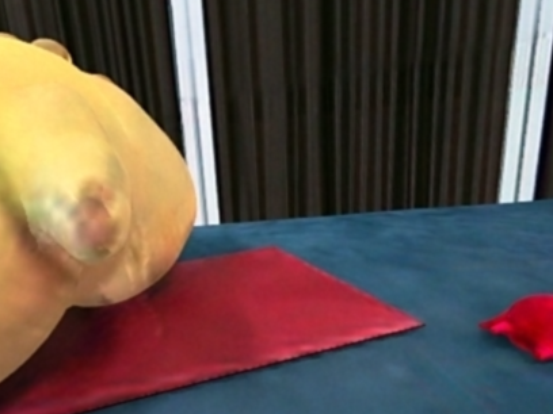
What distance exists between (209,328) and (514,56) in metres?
0.67

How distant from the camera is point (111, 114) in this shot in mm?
123

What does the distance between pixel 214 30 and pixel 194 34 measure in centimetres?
3.3

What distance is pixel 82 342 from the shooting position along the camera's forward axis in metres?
0.11

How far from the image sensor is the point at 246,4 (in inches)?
23.27

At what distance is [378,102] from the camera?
0.63m

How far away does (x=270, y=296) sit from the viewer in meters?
0.15

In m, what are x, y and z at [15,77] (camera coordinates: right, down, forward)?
(-0.076, -0.037, 0.099)

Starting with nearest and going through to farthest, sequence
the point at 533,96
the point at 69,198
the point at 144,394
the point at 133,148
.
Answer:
1. the point at 69,198
2. the point at 144,394
3. the point at 133,148
4. the point at 533,96

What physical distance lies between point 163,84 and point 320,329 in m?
0.60

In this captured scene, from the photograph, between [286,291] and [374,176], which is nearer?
[286,291]

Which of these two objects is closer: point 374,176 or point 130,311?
point 130,311

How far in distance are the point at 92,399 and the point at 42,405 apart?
13mm

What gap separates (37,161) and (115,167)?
0.02m

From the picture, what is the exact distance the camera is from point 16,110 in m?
0.08

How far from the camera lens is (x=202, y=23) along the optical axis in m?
0.58

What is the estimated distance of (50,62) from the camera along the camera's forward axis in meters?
0.11

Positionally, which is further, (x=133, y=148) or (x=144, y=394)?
(x=133, y=148)

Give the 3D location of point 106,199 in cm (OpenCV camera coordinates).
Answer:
(-3.4, -0.1, 6.9)

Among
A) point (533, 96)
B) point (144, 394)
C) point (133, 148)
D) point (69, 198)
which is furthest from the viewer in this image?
point (533, 96)

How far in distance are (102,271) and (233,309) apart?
0.169 ft

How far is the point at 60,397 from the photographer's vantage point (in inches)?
3.44

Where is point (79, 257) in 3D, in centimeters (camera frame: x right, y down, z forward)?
(-3.8, 1.0, 6.4)
